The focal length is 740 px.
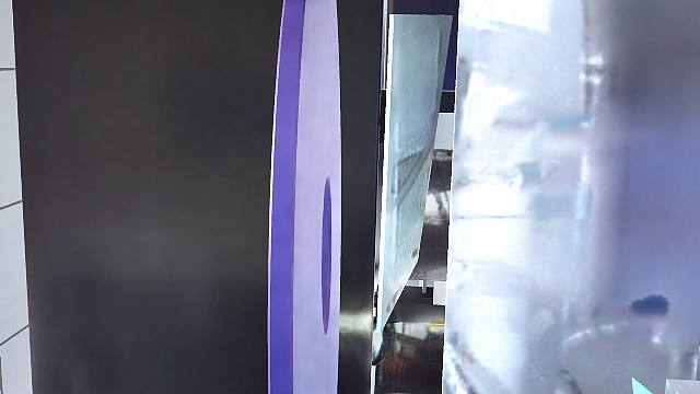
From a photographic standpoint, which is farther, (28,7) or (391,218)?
(28,7)

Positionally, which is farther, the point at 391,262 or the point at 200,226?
the point at 200,226

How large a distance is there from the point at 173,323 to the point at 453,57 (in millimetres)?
1192

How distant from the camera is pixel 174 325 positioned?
710 millimetres

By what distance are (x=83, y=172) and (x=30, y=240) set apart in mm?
87

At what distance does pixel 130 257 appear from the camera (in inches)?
27.60

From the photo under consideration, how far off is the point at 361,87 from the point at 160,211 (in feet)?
0.725

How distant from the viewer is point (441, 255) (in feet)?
2.877

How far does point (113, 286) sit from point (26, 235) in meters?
0.095

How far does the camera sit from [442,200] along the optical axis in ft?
2.839

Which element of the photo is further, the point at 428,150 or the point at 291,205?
the point at 428,150

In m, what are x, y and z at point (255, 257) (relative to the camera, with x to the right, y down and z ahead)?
(-0.088, 0.057, 0.691)

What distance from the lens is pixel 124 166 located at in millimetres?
686

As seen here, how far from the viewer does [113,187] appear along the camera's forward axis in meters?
0.690

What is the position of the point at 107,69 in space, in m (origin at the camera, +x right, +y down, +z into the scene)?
(-0.220, -0.116, 0.671)

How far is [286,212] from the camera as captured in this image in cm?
8.7

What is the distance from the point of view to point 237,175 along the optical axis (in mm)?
679
